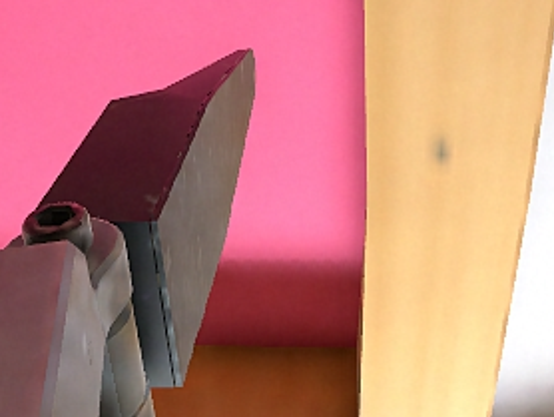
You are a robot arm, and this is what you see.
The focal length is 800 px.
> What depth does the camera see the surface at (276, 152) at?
0.191 meters
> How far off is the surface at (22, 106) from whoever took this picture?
0.192 meters
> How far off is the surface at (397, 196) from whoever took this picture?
0.154 meters
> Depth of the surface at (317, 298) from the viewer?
0.226 meters
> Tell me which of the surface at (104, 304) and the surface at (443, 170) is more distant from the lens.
the surface at (443, 170)
